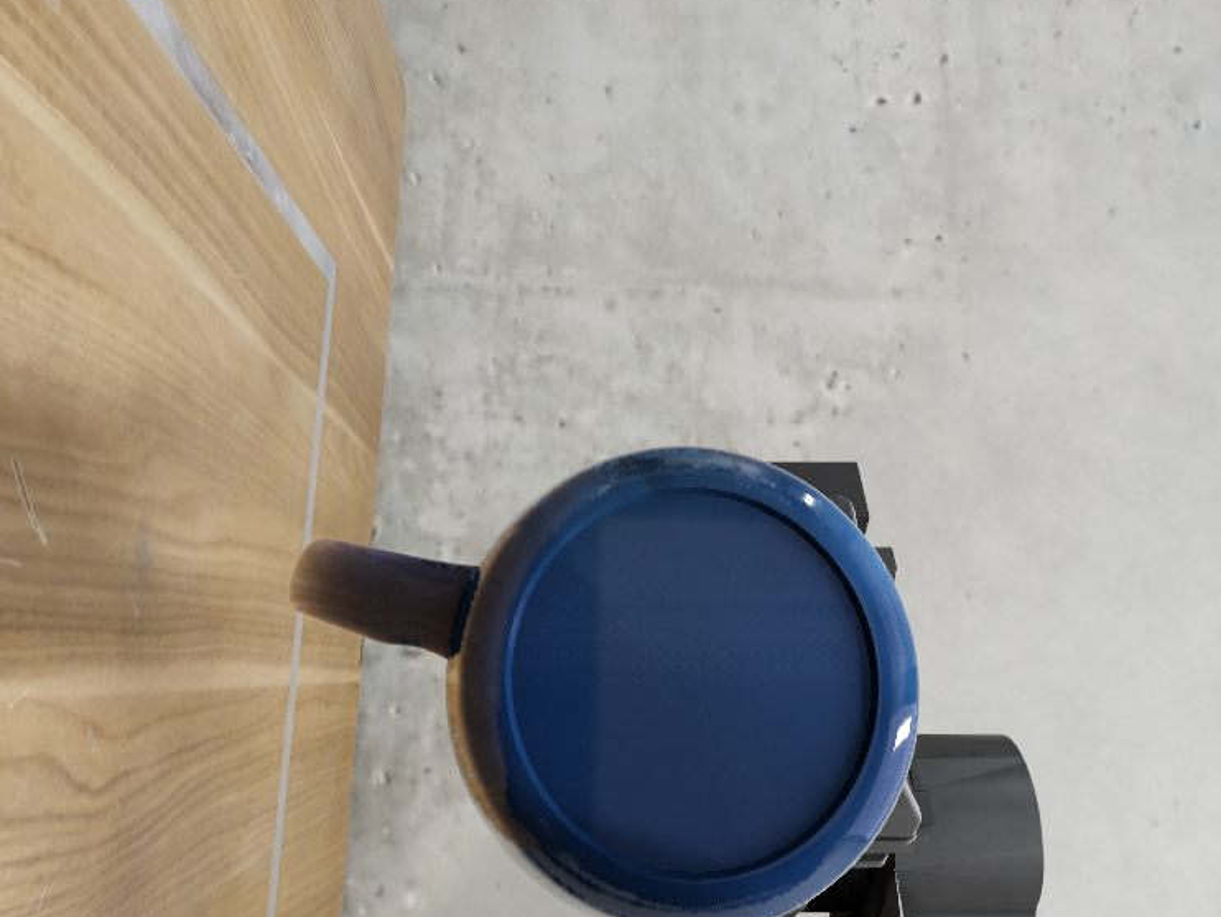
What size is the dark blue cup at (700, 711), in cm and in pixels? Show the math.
True size ≈ 6.8 cm
Endpoints: (523, 507), (842, 875)
Apparent size = √((842 - 523)² + (875 - 507)²) = 487 px
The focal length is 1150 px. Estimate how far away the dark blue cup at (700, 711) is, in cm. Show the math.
Depth = focal length · true size / apparent size = 1150 · 6.8 / 487 = 16.1 cm
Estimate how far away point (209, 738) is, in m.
0.555
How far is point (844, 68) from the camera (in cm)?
111.7
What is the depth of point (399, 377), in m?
1.007
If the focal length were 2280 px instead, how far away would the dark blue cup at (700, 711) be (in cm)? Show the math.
Depth = focal length · true size / apparent size = 2280 · 6.8 / 487 = 31.8 cm
